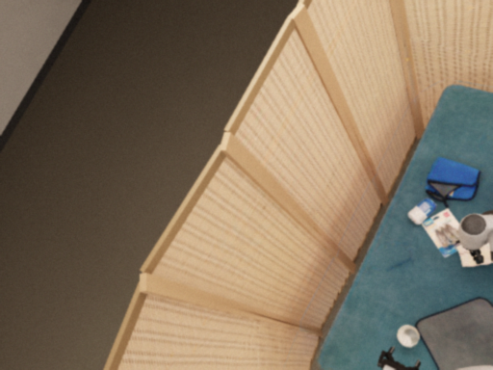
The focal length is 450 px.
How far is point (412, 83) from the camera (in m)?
2.227
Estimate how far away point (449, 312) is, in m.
1.768
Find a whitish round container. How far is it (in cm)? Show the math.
Pixel: (411, 339)
Edges: (399, 327), (416, 344)
Apparent span = sqrt((416 - 399)^2 + (344 - 327)^2) = 24 px
Real span ≈ 9.7 cm
Depth = focal length * real span / apparent span = 450 * 9.7 / 24 = 181.9 cm
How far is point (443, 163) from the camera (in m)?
1.951
